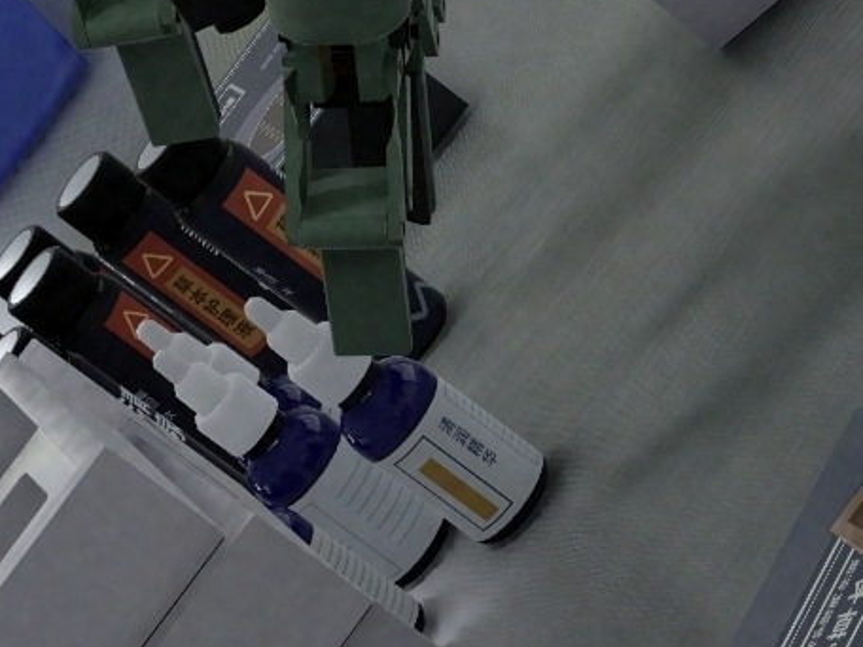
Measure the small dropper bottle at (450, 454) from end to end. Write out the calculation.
Physical span ≈ 6.6 cm
Edge pixels: (357, 384), (530, 514)
Span in pixels = sqrt((530 - 357)^2 + (514 - 384)^2) = 216 px
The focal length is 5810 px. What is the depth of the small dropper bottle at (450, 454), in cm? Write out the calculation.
Depth = focal length * physical span / span in pixels = 5810 * 6.6 / 216 = 177.5 cm
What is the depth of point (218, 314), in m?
1.953
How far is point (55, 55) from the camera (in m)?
2.499
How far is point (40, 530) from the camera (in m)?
1.428
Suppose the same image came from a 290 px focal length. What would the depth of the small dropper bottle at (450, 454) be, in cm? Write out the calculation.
Depth = focal length * physical span / span in pixels = 290 * 6.6 / 216 = 8.9 cm
